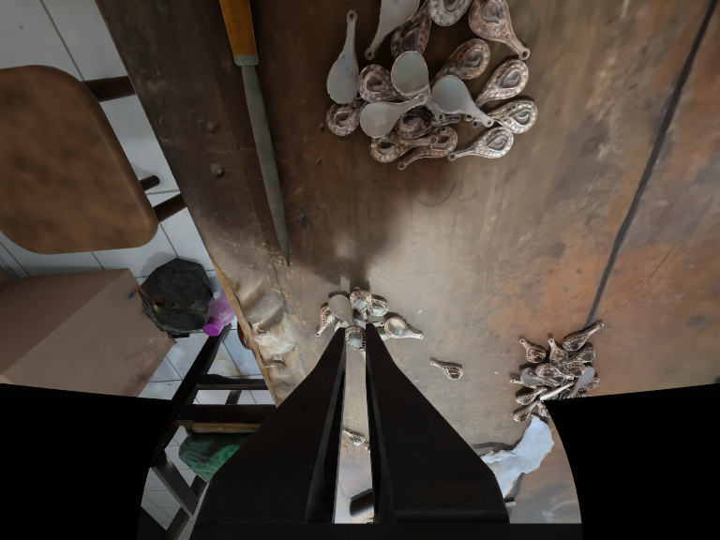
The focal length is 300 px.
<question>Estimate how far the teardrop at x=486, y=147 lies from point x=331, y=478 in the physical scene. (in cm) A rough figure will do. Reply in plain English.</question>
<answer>Best guess: 12 centimeters.</answer>
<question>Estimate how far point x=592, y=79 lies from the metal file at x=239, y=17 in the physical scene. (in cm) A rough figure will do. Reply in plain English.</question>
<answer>Best guess: 11 centimeters.</answer>
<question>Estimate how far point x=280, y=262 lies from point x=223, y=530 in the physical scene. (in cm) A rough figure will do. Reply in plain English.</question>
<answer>Best guess: 10 centimeters.</answer>
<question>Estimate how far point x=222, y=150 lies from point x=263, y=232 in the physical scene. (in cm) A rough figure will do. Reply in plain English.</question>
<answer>Best guess: 3 centimeters.</answer>
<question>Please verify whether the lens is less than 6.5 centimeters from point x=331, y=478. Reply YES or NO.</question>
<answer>NO.</answer>
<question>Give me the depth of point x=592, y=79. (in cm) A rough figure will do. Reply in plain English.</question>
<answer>It's roughly 10 centimeters from the lens.</answer>
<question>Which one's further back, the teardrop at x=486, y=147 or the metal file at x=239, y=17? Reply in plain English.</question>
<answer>Looks like the teardrop.</answer>
